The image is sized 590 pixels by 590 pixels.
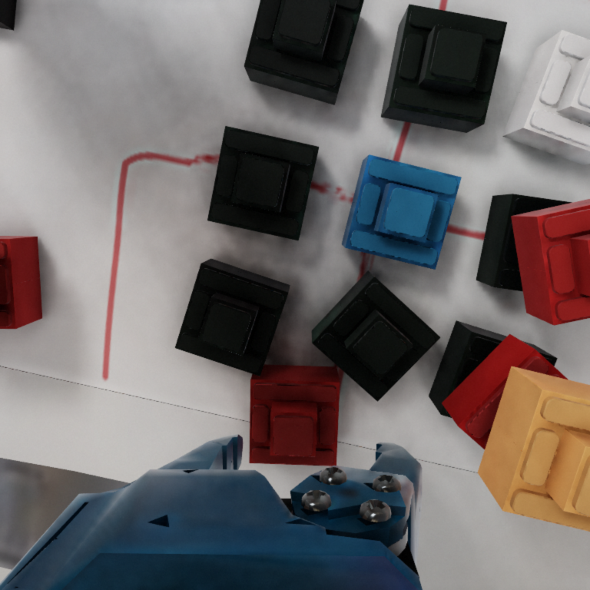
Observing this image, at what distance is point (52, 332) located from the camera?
0.21 meters

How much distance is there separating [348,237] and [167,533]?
12.1 cm

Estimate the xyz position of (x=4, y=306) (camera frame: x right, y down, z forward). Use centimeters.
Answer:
(-10.2, 0.4, 18.6)

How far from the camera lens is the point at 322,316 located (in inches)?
8.06

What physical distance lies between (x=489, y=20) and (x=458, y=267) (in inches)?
3.28

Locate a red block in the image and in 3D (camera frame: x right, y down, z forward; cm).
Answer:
(294, 396), at (0.0, 3.6, 18.7)

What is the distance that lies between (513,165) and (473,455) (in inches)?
4.46

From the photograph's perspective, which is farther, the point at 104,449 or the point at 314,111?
the point at 104,449

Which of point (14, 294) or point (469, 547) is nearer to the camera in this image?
point (14, 294)

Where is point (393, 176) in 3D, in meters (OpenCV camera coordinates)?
(0.033, -0.039, 0.175)

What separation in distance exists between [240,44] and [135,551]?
17.1cm

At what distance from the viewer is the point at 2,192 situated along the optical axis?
200 mm

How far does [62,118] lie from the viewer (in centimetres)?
19.5

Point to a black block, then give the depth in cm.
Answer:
(420, 87), 17.2 cm

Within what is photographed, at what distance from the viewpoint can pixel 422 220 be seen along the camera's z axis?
0.549 ft

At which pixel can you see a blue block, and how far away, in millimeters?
[401,202], 167 millimeters

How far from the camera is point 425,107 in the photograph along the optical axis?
0.17 meters

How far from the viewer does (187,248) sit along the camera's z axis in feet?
0.66

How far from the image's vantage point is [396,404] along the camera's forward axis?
0.687 feet

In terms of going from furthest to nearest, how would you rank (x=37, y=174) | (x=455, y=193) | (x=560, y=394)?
(x=37, y=174)
(x=455, y=193)
(x=560, y=394)
